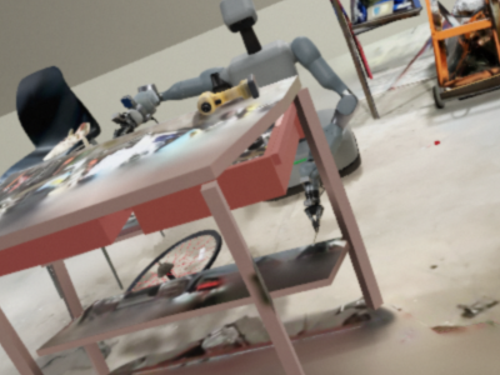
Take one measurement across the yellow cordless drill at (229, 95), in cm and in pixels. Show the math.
Actual span ~ 19.8 cm
Endpoints: (197, 108), (257, 85)
Span in pixels = sqrt((257 - 197)**2 + (108 - 85)**2) = 64 px
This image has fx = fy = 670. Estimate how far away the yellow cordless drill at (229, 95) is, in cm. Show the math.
Depth = focal length * actual span / span in pixels = 670 * 19.8 / 64 = 207.3 cm
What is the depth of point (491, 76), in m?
3.624
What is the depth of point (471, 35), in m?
3.787
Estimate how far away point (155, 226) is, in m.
1.975
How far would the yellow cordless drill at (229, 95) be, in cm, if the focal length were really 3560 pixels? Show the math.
Depth = focal length * actual span / span in pixels = 3560 * 19.8 / 64 = 1101.4 cm
